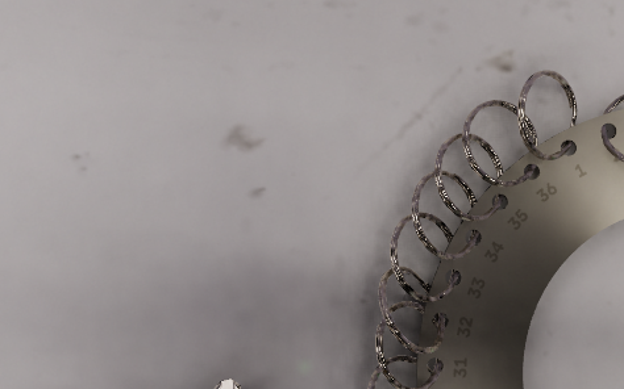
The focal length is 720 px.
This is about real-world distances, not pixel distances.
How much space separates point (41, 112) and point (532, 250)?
5.12 inches

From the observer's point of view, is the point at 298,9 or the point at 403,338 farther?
the point at 298,9

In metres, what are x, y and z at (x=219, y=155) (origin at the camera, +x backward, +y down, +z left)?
(-0.184, -0.010, 0.024)

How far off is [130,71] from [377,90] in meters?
0.064

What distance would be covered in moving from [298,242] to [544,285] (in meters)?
0.064

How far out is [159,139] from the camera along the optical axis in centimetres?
18.3

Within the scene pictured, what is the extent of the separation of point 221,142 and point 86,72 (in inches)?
1.53

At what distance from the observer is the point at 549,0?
0.195 metres

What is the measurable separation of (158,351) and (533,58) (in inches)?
4.87

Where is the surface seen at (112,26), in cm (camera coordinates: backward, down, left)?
(-18.3, -4.3, 5.1)

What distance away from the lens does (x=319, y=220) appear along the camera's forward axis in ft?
0.607

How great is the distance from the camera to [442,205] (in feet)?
0.618

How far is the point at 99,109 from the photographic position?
0.182 metres

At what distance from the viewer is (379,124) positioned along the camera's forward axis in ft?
0.618

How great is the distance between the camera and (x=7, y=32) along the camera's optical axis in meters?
0.181

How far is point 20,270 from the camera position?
177 mm

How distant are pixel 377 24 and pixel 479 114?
3.6 centimetres

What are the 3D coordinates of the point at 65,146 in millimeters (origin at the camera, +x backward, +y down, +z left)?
(-180, -12, 63)

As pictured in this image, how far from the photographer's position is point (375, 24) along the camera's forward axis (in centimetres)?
19.0
